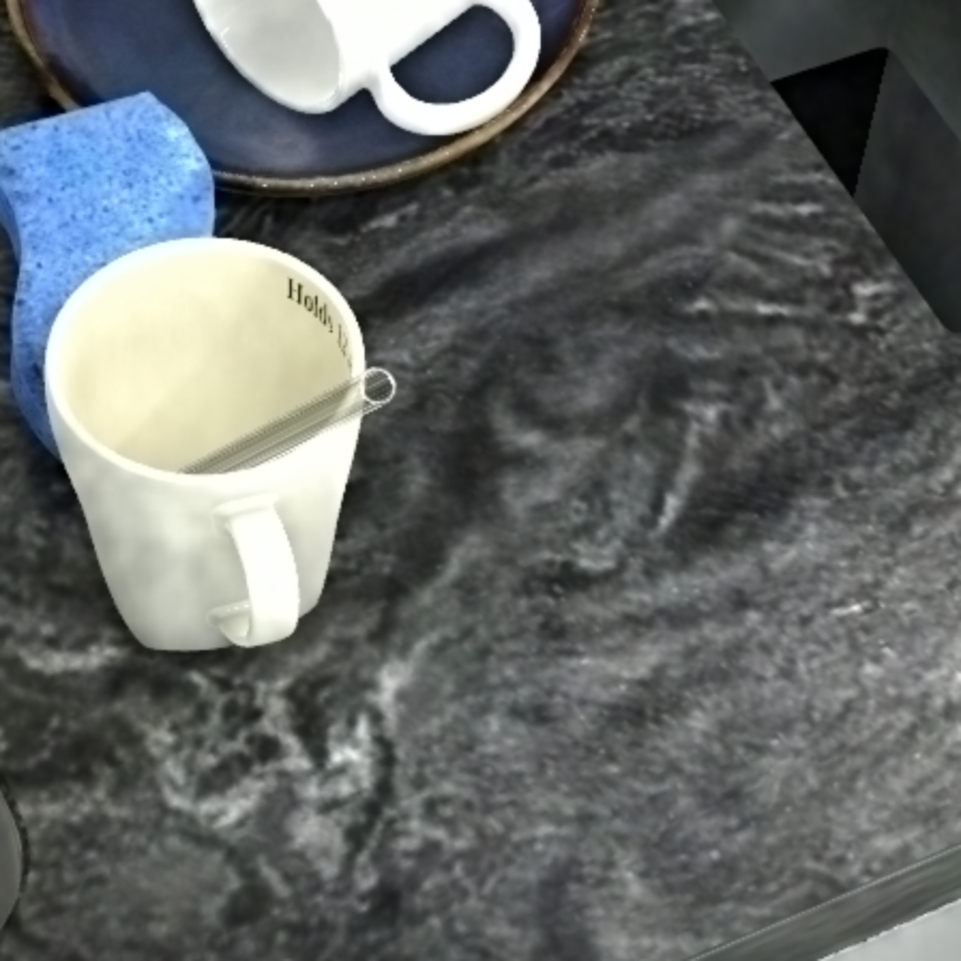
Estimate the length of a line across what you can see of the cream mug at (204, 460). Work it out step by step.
Real size ≈ 13.0 cm
Opposite edges: (204, 238), (204, 649)
Apparent size = 649 - 238 = 411 px
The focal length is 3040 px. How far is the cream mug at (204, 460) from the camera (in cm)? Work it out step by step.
Depth = focal length · real size / apparent size = 3040 · 13.0 / 411 = 96.2 cm
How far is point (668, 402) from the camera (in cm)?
103.7
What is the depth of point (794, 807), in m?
0.943
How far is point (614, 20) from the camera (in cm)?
114.9
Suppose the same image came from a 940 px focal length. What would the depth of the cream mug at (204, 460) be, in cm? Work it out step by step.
Depth = focal length · real size / apparent size = 940 · 13.0 / 411 = 29.7 cm
